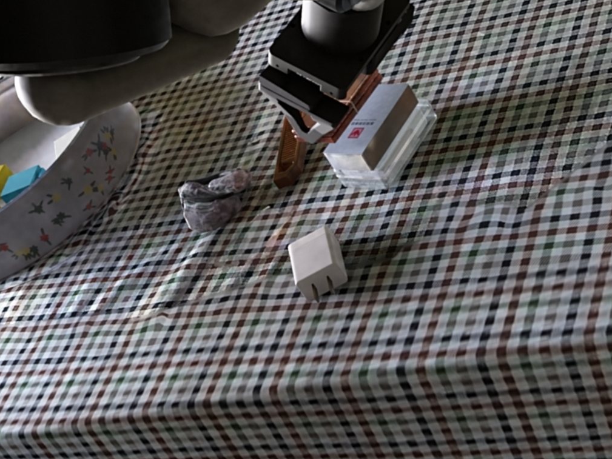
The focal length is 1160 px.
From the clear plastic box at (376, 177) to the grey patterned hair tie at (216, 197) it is 6.2 inches.
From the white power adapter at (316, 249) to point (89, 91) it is 17.8 inches.
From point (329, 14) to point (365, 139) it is 5.7 inches.
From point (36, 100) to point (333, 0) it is 13.1 inches.
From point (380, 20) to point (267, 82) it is 3.6 inches.
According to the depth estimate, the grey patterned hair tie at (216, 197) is 39.4 inches from the camera.
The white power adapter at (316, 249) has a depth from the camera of 34.6 inches.
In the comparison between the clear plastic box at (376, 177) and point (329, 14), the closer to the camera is point (329, 14).
